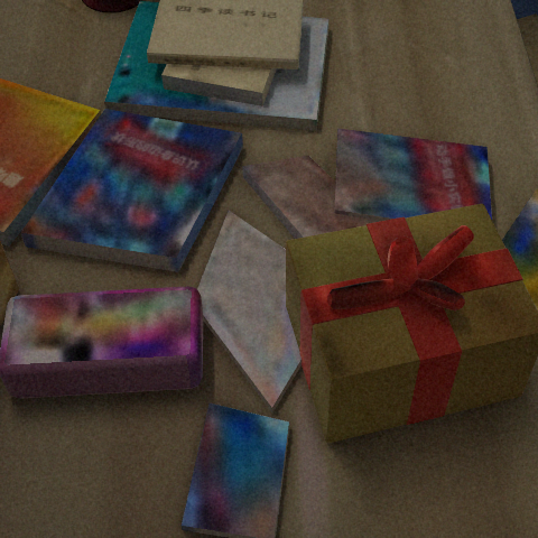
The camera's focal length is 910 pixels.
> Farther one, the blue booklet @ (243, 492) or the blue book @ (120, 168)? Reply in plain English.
In this photo, of the blue booklet @ (243, 492) and the blue book @ (120, 168), the more distant one is the blue book.
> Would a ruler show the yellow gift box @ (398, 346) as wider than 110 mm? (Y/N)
Y
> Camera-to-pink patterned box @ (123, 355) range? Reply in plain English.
Relative to the camera, the pink patterned box @ (123, 355) sits at a depth of 845 mm.
